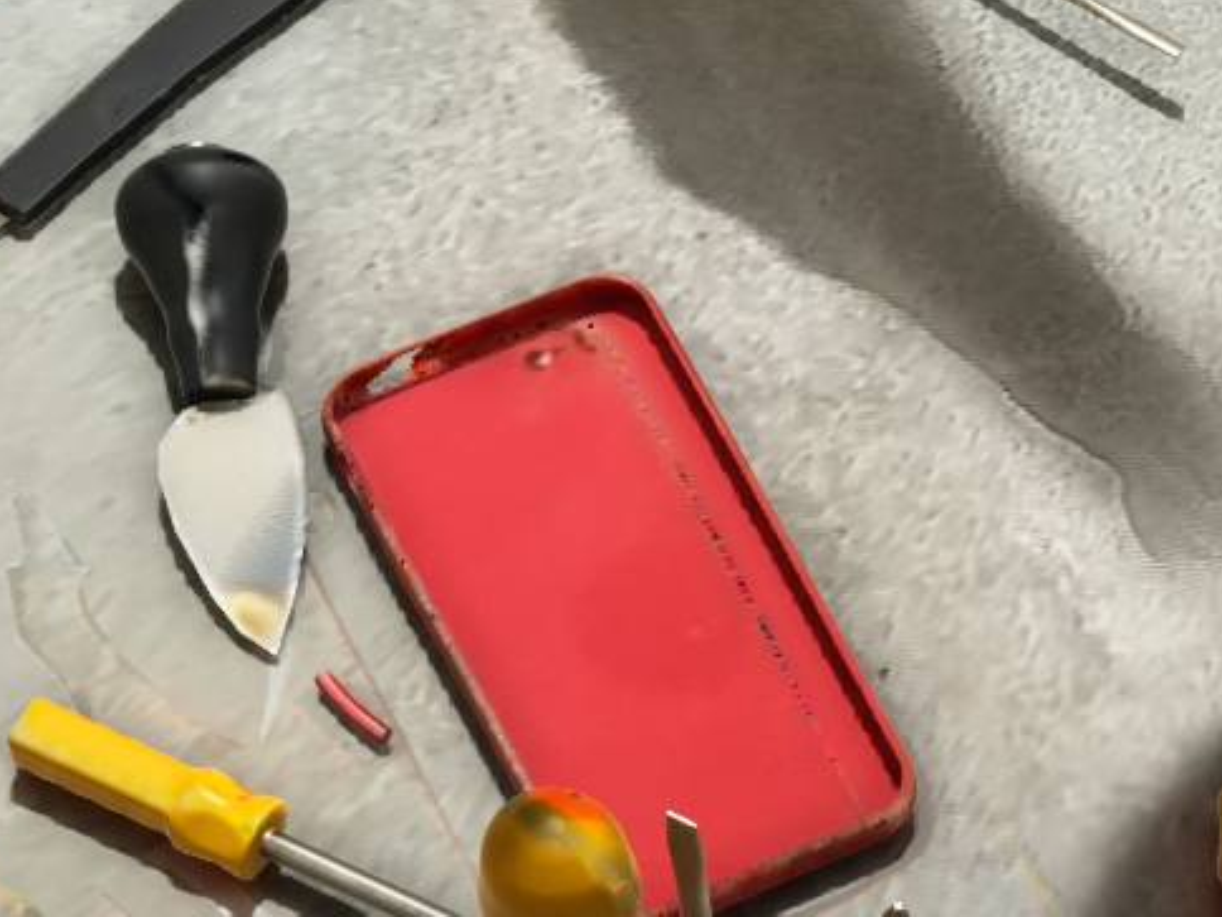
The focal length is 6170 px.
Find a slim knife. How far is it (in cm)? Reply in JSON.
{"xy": [117, 97], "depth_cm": 129.9}
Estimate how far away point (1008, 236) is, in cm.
126.5
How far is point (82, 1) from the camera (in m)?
1.32
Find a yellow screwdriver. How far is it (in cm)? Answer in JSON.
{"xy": [190, 802], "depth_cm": 118.8}
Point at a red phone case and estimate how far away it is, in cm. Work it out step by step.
Pixel: (682, 612)
Endpoints: (462, 688), (777, 516)
Apparent size = √((777 − 462)² + (688 − 516)²) = 359 px
Physical size ≈ 7.2 cm
Distance = focal length × physical size ÷ apparent size = 6170 × 7.2 ÷ 359 = 123.7 cm
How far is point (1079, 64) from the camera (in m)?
1.29
